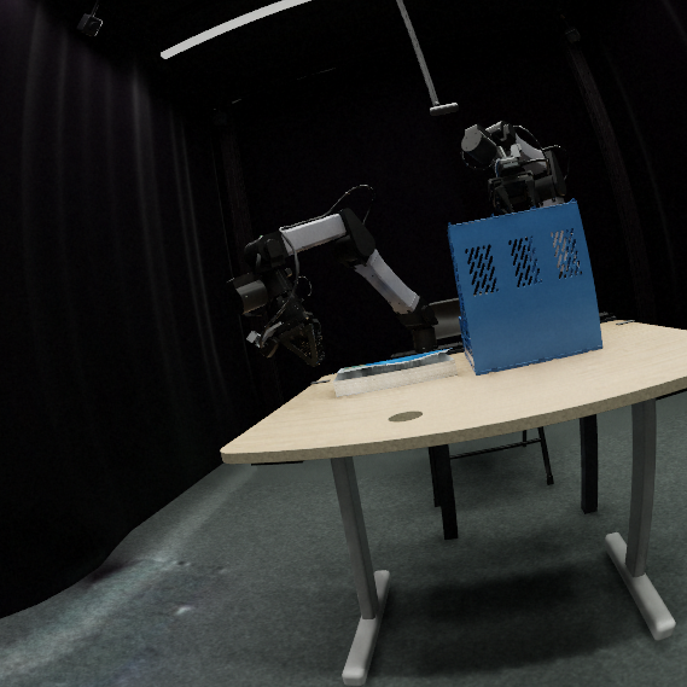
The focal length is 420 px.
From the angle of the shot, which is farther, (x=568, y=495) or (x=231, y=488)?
(x=231, y=488)

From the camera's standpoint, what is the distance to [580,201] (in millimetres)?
1962

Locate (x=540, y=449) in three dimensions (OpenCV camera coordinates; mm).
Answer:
(846, 468, 1661)

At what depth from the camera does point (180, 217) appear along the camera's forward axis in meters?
1.888

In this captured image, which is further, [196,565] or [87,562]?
[196,565]

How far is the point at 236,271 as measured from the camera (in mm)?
2444

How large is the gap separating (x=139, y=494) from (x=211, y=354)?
89.8cm

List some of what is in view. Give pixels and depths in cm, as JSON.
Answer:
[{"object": "blue plastic file rack", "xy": [560, 307], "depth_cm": 69.4}, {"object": "book", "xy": [367, 383], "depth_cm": 79.8}]

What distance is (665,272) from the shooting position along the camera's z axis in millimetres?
1796

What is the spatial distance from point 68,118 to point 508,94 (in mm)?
2186

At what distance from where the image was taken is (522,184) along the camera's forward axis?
2.576 ft

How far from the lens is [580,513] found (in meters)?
1.098

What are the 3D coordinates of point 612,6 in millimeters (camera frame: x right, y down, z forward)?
(1453, -1670, 1376)

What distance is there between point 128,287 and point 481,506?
150.4cm

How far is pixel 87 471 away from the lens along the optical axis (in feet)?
3.505

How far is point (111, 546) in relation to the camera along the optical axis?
1.070 metres

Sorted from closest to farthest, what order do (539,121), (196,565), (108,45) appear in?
(196,565) < (108,45) < (539,121)

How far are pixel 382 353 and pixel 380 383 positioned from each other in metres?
1.529
